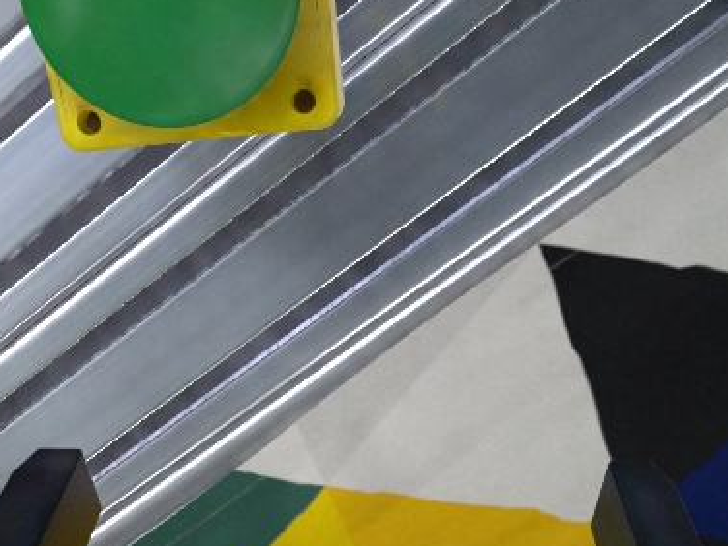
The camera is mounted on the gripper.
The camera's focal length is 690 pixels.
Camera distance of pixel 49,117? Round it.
24 centimeters
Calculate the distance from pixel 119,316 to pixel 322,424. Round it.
9 centimeters
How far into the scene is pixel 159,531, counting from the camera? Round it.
28 centimeters
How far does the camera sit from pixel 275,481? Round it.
27 centimeters
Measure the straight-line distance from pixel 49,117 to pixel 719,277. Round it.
24 centimeters
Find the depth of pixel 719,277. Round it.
25 centimeters
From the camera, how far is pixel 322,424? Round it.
27 centimeters
